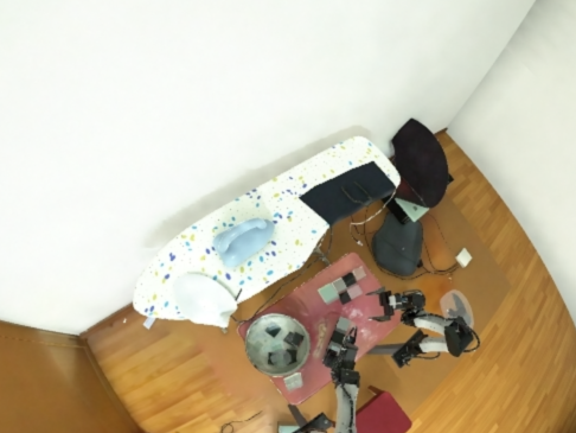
**The clothes iron at pixel (x=245, y=235) or the round tin at pixel (x=304, y=354): which one is farther away from the camera?**
The round tin

**Say which is more distant from the camera: the dark grey bag at pixel (x=407, y=247) or the dark red stool.**
The dark grey bag

**Before I go further, how long is the clothes iron at pixel (x=245, y=235)? Report lengths in mm. Say it as you would aloud.**
Two hundred fourteen millimetres

